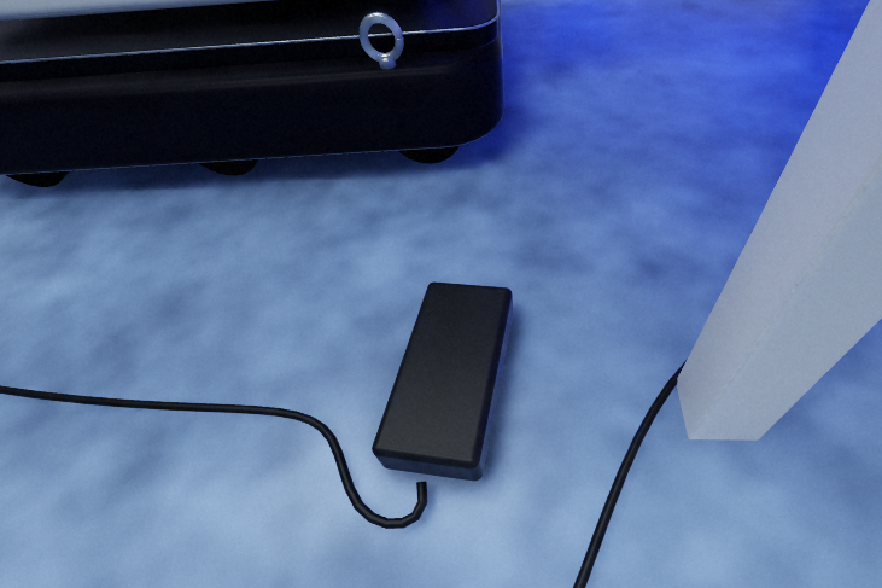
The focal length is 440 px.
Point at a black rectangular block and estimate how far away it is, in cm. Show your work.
Position in the image: (431, 383)
Opposite edges: (399, 369), (499, 388)
Apparent span = √((499 − 399)² + (388 − 369)²) = 102 px
Physical span ≈ 7.6 cm
Distance from the camera = focal length × physical span ÷ apparent span = 440 × 7.6 ÷ 102 = 32.8 cm
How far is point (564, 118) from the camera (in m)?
0.596
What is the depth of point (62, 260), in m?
0.482
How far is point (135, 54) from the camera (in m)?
0.453
